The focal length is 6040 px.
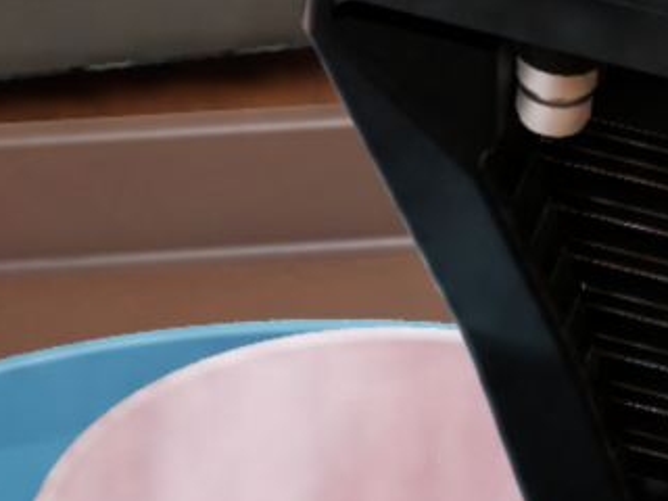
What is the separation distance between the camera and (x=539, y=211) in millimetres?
491

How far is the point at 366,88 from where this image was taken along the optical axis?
1.567 ft

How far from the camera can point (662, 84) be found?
479mm

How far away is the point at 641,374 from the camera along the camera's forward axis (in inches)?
19.97

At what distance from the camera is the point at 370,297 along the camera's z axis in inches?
31.08

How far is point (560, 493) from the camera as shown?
0.513 meters

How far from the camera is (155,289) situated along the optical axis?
79.0 centimetres

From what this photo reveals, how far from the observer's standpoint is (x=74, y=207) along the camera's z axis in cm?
79.3

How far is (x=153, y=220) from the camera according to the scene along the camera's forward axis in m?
0.794
